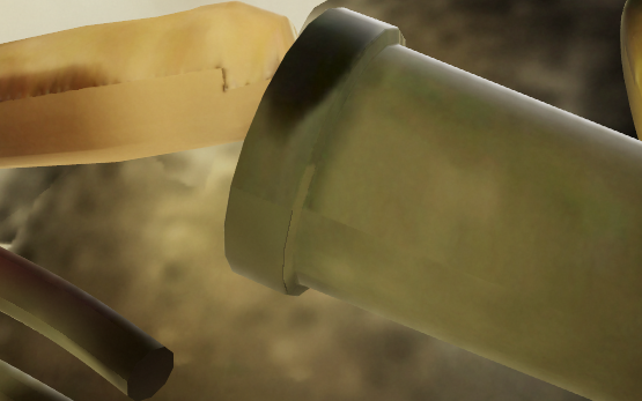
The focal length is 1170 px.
Of the spot at (547, 327) and the red handled pliers located at (4, 394), which has the smaller depth?
spot at (547, 327)
whether the spot at (138, 188) is farther from the viewer than the spot at (315, 225)
Yes
Order the spot at (74, 42) and the green pipe fitting located at (577, 295) by distance to the camera: which is closest?
green pipe fitting located at (577, 295)
Range to the spot at (117, 364), in centimetres?
23.4
Assess if the spot at (330, 104) is at a larger distance from the camera than the spot at (285, 35).
No
Between the spot at (74, 42) and the red handled pliers located at (4, 394), what's the distance, in centimetres?
7.6
